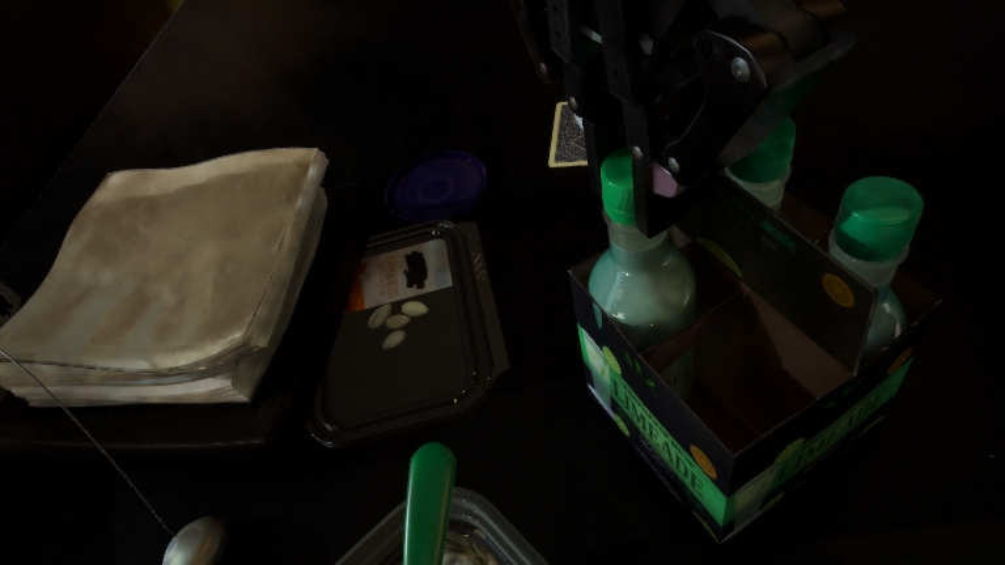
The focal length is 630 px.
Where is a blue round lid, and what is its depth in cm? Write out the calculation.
Position in the image: (459, 171)
Opposite edges: (386, 191), (486, 181)
Size in the image = √((486 - 386)² + (191 - 181)²) = 100 px
Real size ≈ 8.7 cm
Distance = focal length × real size / size in the image = 630 × 8.7 / 100 = 54.8 cm
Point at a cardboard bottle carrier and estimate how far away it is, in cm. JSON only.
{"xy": [770, 352], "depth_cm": 28.1}
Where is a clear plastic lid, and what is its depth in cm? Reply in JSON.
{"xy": [364, 391], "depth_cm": 41.3}
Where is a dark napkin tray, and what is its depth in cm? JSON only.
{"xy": [234, 428], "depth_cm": 37.4}
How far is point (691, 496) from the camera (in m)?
0.303
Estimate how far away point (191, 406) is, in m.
0.398
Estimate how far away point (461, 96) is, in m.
0.618
